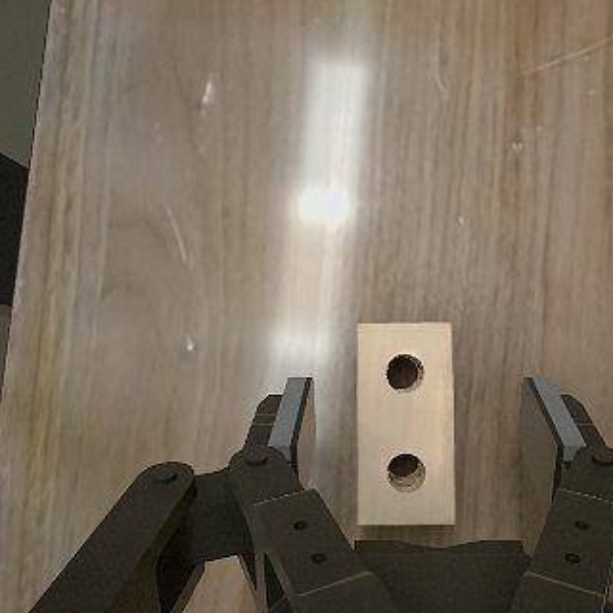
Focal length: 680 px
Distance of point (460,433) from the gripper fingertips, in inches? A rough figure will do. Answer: 2 in
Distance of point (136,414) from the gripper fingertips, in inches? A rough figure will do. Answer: 4 in
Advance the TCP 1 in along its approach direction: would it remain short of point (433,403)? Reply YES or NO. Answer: NO
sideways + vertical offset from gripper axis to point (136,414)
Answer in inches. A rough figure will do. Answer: left 4 in, then down 1 in
